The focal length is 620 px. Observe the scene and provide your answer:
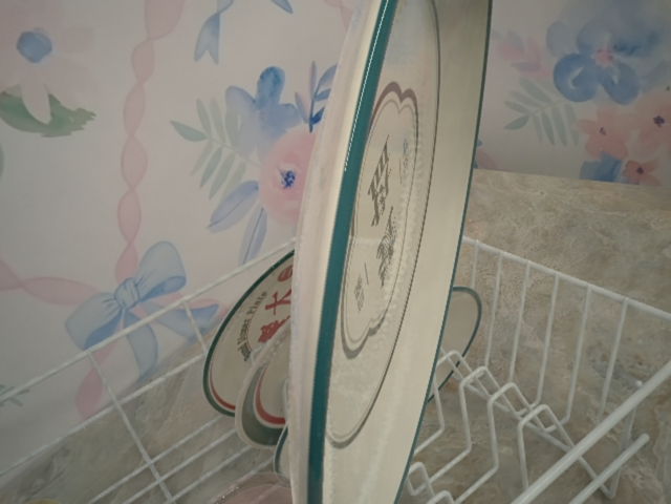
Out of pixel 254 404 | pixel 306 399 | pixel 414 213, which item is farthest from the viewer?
pixel 254 404

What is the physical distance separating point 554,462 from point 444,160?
30.2 cm

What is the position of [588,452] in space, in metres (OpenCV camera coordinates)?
(0.178, 0.140, 0.434)

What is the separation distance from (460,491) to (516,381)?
0.115 meters

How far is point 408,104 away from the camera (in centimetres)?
16.6

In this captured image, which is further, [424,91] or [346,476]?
[424,91]

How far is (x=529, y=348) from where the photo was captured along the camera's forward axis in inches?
21.14

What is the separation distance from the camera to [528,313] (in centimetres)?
57.6

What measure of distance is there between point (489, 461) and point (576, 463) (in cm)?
5.9

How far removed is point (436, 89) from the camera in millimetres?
195

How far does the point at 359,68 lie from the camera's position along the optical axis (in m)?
0.077

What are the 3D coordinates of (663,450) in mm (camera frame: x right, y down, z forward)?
(223, 135, 420)

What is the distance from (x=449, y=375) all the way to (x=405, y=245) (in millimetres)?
307

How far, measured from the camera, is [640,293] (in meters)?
0.562

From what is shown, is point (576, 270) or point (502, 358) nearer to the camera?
point (502, 358)

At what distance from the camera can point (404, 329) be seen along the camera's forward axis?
0.699 ft

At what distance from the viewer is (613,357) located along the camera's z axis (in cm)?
39.1
